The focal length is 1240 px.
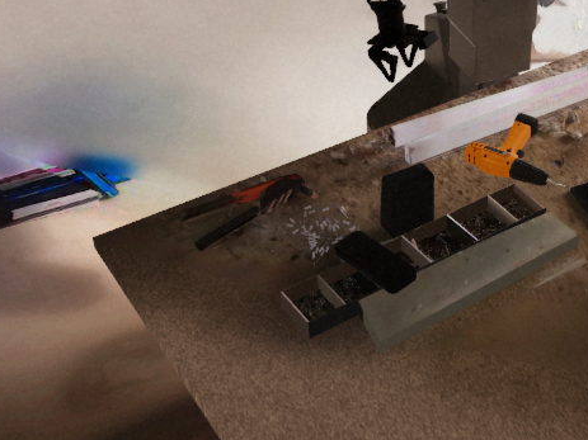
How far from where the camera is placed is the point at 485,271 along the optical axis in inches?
92.09

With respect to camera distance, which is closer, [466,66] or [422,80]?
[466,66]

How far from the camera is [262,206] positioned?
256.3 centimetres

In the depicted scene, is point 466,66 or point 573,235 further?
point 466,66

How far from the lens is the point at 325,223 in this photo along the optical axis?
8.295 feet

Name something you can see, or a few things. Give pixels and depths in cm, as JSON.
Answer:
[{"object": "yellow cordless drill", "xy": [516, 168], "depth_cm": 257.3}, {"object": "black case", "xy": [391, 271], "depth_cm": 232.1}, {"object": "long grey-green slab", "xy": [470, 282], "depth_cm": 232.3}, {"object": "white profile bar", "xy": [440, 138], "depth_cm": 266.3}]

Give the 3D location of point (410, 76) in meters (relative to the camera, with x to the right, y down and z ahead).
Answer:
(0.335, -0.411, 3.535)

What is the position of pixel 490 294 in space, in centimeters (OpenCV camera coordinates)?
(37.3, 14.2, 234.7)

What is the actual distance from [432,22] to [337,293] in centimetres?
127.7

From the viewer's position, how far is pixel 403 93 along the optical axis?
352.0cm

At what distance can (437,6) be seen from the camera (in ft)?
11.215

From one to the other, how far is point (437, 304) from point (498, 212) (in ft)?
1.006

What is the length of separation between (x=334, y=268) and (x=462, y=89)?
108.6cm

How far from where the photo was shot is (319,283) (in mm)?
2367

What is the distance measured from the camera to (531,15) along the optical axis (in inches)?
121.44

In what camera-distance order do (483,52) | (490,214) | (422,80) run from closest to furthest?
(490,214), (483,52), (422,80)

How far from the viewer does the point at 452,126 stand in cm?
269.1

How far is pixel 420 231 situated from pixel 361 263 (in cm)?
17.5
